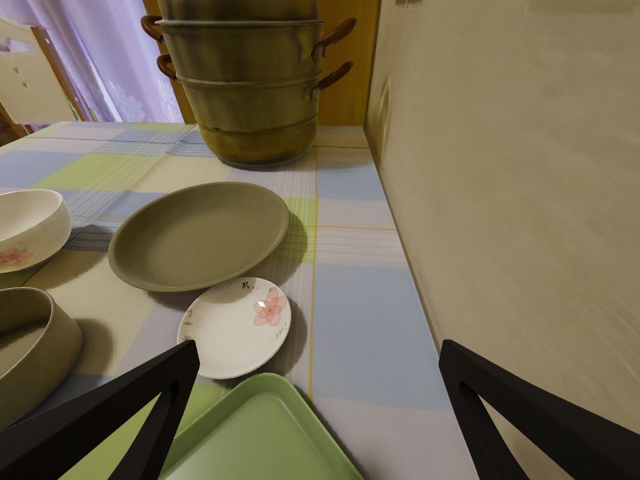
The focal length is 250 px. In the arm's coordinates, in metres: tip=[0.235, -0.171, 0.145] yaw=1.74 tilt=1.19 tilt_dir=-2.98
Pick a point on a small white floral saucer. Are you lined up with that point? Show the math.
Small white floral saucer: at (237, 343)
Where the gripper would land if lowered straight down: (319, 421)
Gap right in the picture ≈ -0.075 m
Gap up in the picture ≈ 0.061 m
Picture right, in the arm's axes = (cos(yaw), sin(yaw)) = (cos(1.74), sin(1.74)) = (-0.168, 0.986)
Picture up, in the arm's axes = (-sin(yaw), cos(yaw)) = (-0.986, -0.168)
Move = gap right × picture right + gap up × picture up = -0.075 × (-0.168, 0.986) + 0.061 × (-0.986, -0.168) = (-0.048, -0.084) m
New position = tip + move = (0.235, -0.171) + (-0.048, -0.084) = (0.187, -0.255) m
Length of the move = √((-0.048)² + (-0.084)²) = 0.097 m
Lined up (within 0.02 m)? 0.097 ≥ 0.02, so no
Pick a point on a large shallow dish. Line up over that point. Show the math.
Large shallow dish: at (220, 230)
Where the gripper would land if lowered straight down: (319, 421)
Gap right in the picture ≈ -0.141 m
Gap up in the picture ≈ 0.226 m
Picture right, in the arm's axes = (cos(yaw), sin(yaw)) = (cos(1.74), sin(1.74)) = (-0.168, 0.986)
Picture up, in the arm's axes = (-sin(yaw), cos(yaw)) = (-0.986, -0.168)
Move = gap right × picture right + gap up × picture up = -0.141 × (-0.168, 0.986) + 0.226 × (-0.986, -0.168) = (-0.199, -0.177) m
New position = tip + move = (0.235, -0.171) + (-0.199, -0.177) = (0.036, -0.348) m
Length of the move = √((-0.199)² + (-0.177)²) = 0.266 m
Lined up before the move (within 0.02 m)? 0.266 ≥ 0.02, so no
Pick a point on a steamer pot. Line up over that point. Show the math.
Steamer pot: at (264, 124)
Where the gripper would land if lowered straight down: (319, 421)
Gap right in the picture ≈ -0.097 m
Gap up in the picture ≈ 0.407 m
Picture right, in the arm's axes = (cos(yaw), sin(yaw)) = (cos(1.74), sin(1.74)) = (-0.168, 0.986)
Picture up, in the arm's axes = (-sin(yaw), cos(yaw)) = (-0.986, -0.168)
Move = gap right × picture right + gap up × picture up = -0.097 × (-0.168, 0.986) + 0.407 × (-0.986, -0.168) = (-0.385, -0.164) m
New position = tip + move = (0.235, -0.171) + (-0.385, -0.164) = (-0.150, -0.335) m
Length of the move = √((-0.385)² + (-0.164)²) = 0.418 m
Lined up before the move (within 0.02 m)? 0.418 ≥ 0.02, so no
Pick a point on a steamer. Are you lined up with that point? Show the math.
Steamer: at (251, 58)
Where the gripper would land if lowered straight down: (319, 421)
Gap right in the picture ≈ -0.099 m
Gap up in the picture ≈ 0.397 m
Picture right, in the arm's axes = (cos(yaw), sin(yaw)) = (cos(1.74), sin(1.74)) = (-0.168, 0.986)
Picture up, in the arm's axes = (-sin(yaw), cos(yaw)) = (-0.986, -0.168)
Move = gap right × picture right + gap up × picture up = -0.099 × (-0.168, 0.986) + 0.397 × (-0.986, -0.168) = (-0.375, -0.164) m
New position = tip + move = (0.235, -0.171) + (-0.375, -0.164) = (-0.140, -0.335) m
Length of the move = √((-0.375)² + (-0.164)²) = 0.409 m
Lined up (within 0.02 m)? 0.409 ≥ 0.02, so no
